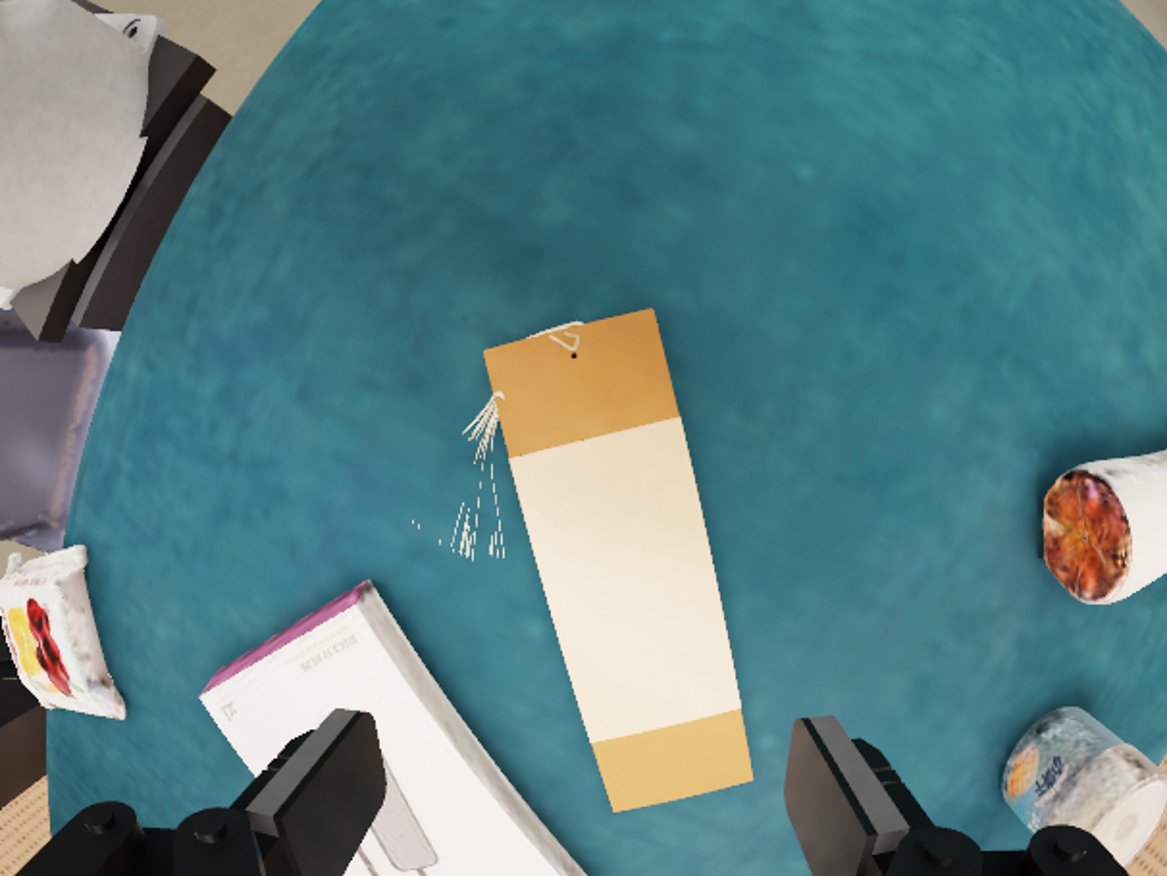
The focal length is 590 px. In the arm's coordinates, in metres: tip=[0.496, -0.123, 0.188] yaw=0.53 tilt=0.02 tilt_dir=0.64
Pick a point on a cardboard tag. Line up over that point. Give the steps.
Cardboard tag: at (644, 736)
Where the gripper would land: (593, 575)
Error right in the image ≈ 0.021 m
Error up in the image ≈ -0.076 m
Image right, in the arm's axes = (cos(yaw), sin(yaw)) = (cos(0.53), sin(0.53)) = (0.863, 0.506)
Image up, in the arm's axes = (-sin(yaw), cos(yaw)) = (-0.506, 0.863)
Move = error right × image right + error up × image up = 0.021 × (0.863, 0.506) + (-0.076) × (-0.506, 0.863) = (0.057, -0.055) m
Target = tip + move = (0.496, -0.123) + (0.057, -0.055) = (0.553, -0.178) m
Length of the move = √(0.057² + (-0.055)²) = 0.079 m
Lined up before moving (within 0.02 m)? 0.079 ≥ 0.02, so no
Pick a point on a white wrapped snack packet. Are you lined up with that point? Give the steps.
White wrapped snack packet: at (60, 628)
Where the gripper would land: (593, 575)
Error right in the image ≈ -0.288 m
Error up in the image ≈ -0.036 m
Image right, in the arm's axes = (cos(yaw), sin(yaw)) = (cos(0.53), sin(0.53)) = (0.863, 0.506)
Image up, in the arm's axes = (-sin(yaw), cos(yaw)) = (-0.506, 0.863)
Move = error right × image right + error up × image up = -0.288 × (0.863, 0.506) + (-0.036) × (-0.506, 0.863) = (-0.230, -0.177) m
Target = tip + move = (0.496, -0.123) + (-0.230, -0.177) = (0.266, -0.300) m
Length of the move = √((-0.230)² + (-0.177)²) = 0.290 m
Lined up (within 0.02 m)? 0.290 ≥ 0.02, so no
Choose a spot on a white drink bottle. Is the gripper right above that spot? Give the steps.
White drink bottle: at (1156, 499)
Where the gripper would land: (593, 575)
Error right in the image ≈ 0.237 m
Error up in the image ≈ 0.037 m
Image right, in the arm's axes = (cos(yaw), sin(yaw)) = (cos(0.53), sin(0.53)) = (0.863, 0.506)
Image up, in the arm's axes = (-sin(yaw), cos(yaw)) = (-0.506, 0.863)
Move = error right × image right + error up × image up = 0.237 × (0.863, 0.506) + 0.037 × (-0.506, 0.863) = (0.186, 0.152) m
Target = tip + move = (0.496, -0.123) + (0.186, 0.152) = (0.682, 0.029) m
Length of the move = √(0.186² + 0.152²) = 0.240 m
Lined up (within 0.02 m)? 0.240 ≥ 0.02, so no
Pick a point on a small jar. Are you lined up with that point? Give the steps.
Small jar: at (1056, 736)
Where the gripper would land: (593, 575)
Error right in the image ≈ 0.240 m
Error up in the image ≈ -0.094 m
Image right, in the arm's axes = (cos(yaw), sin(yaw)) = (cos(0.53), sin(0.53)) = (0.863, 0.506)
Image up, in the arm's axes = (-sin(yaw), cos(yaw)) = (-0.506, 0.863)
Move = error right × image right + error up × image up = 0.240 × (0.863, 0.506) + (-0.094) × (-0.506, 0.863) = (0.255, 0.040) m
Target = tip + move = (0.496, -0.123) + (0.255, 0.040) = (0.751, -0.083) m
Length of the move = √(0.255² + 0.040²) = 0.258 m
Lined up (within 0.02 m)? 0.258 ≥ 0.02, so no
